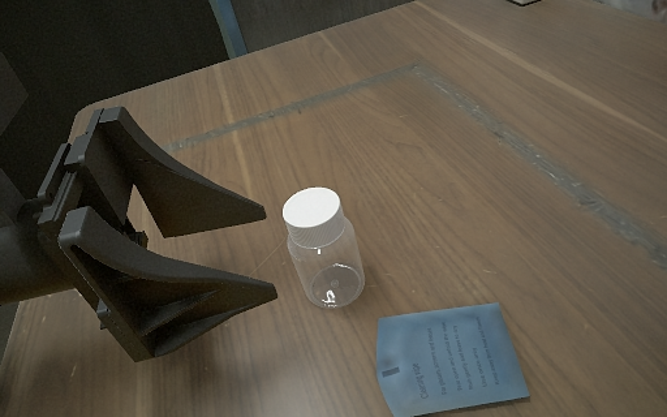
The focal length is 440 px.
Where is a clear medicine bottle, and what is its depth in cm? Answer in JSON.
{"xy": [340, 278], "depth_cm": 28.9}
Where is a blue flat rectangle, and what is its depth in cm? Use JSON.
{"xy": [468, 361], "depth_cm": 26.0}
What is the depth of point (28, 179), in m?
1.855
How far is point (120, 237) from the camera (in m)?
0.214
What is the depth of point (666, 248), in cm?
29.6
